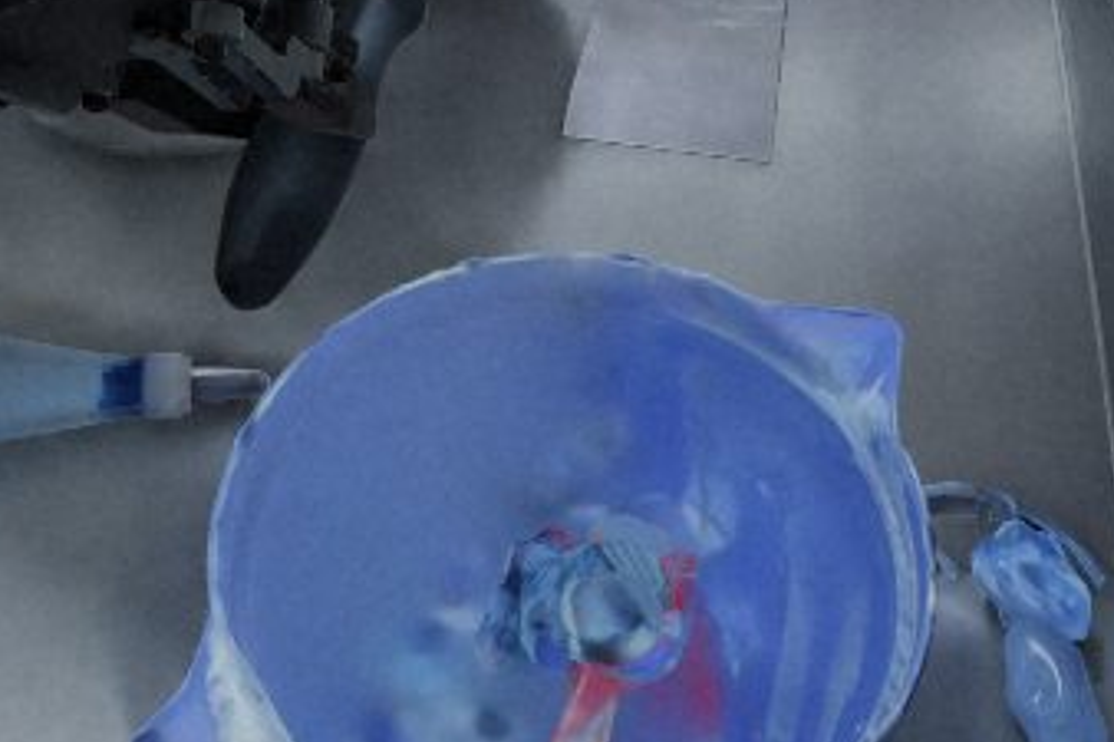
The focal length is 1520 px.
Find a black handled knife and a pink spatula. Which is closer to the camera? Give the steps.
Black handled knife: at (285, 166), depth ≈ 34.8 cm
Pink spatula: at (588, 605), depth ≈ 43.8 cm
Compare the depths: 34.8 < 43.8
Closer to the camera: black handled knife
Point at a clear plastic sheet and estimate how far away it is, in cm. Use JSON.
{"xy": [693, 80], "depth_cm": 68.0}
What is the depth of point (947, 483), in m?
0.53
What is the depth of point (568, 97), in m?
0.68
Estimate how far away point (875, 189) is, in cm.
63.4
